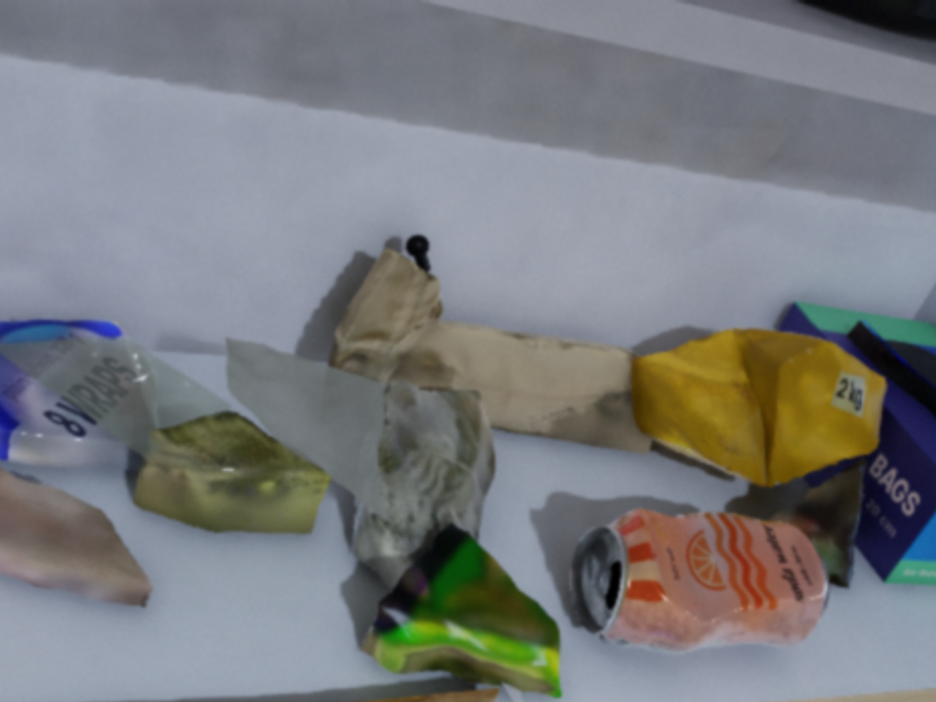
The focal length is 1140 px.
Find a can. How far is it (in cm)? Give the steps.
Position in the image: (703, 584)
Opposite edges: (569, 577), (829, 589)
Span in pixels = √((829 − 569)² + (589 − 577)²) = 260 px
Real span ≈ 13.0 cm
Distance from the camera = focal length × real span / span in pixels = 1140 × 13.0 / 260 = 57.0 cm
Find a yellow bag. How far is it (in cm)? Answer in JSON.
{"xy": [763, 403], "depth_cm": 68.7}
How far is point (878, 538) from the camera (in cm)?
70.7
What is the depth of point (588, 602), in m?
0.581
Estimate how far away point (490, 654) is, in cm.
51.6
